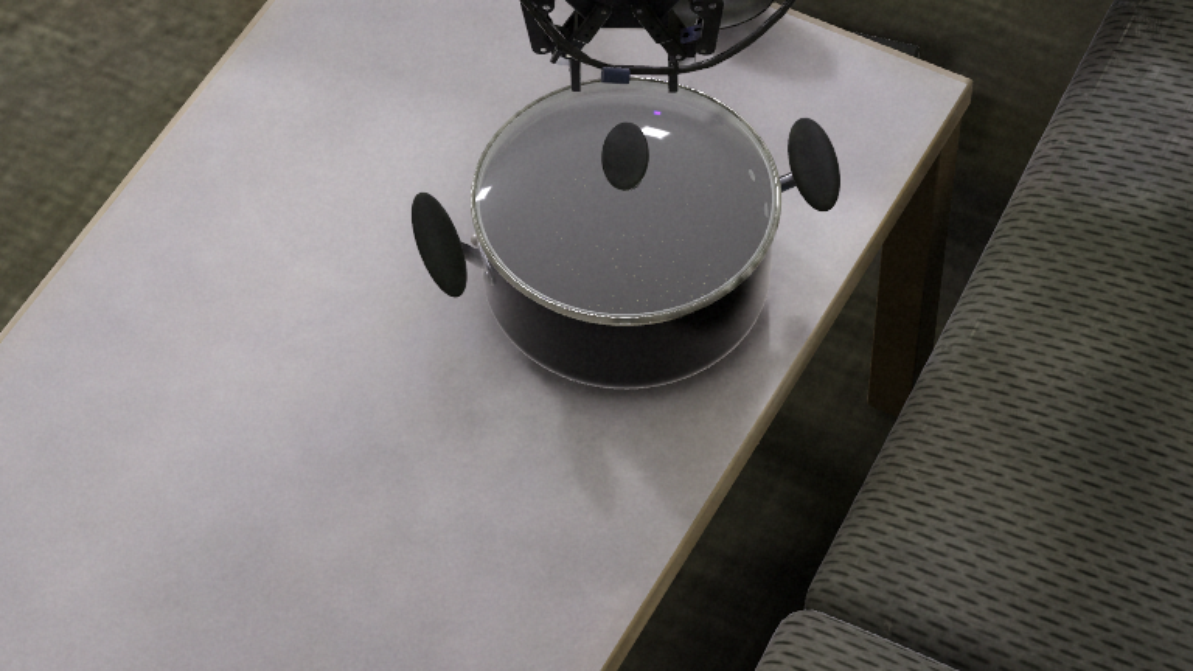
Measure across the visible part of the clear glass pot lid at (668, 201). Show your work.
Physical span ≈ 23.3 cm
Edges: (471, 201), (781, 201)
Span in the image = 781 - 471 = 310 px
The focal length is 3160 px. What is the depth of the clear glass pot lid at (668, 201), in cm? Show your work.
Distance from the camera = focal length * physical span / span in the image = 3160 * 23.3 / 310 = 237.5 cm
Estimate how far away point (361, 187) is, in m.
2.53
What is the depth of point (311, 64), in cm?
261.0
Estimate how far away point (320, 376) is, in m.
2.42
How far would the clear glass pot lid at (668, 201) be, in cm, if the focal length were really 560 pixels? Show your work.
Distance from the camera = focal length * physical span / span in the image = 560 * 23.3 / 310 = 42.1 cm
